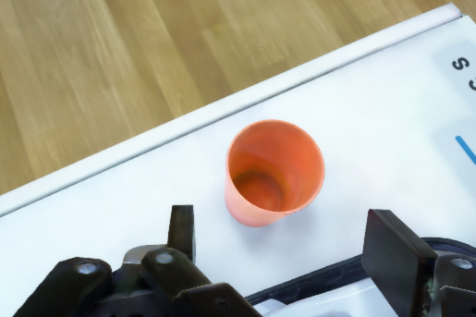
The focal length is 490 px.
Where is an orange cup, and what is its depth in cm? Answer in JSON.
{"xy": [270, 186], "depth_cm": 24.9}
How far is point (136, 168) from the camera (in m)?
0.256
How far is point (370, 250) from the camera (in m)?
0.161
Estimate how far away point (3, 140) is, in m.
0.386
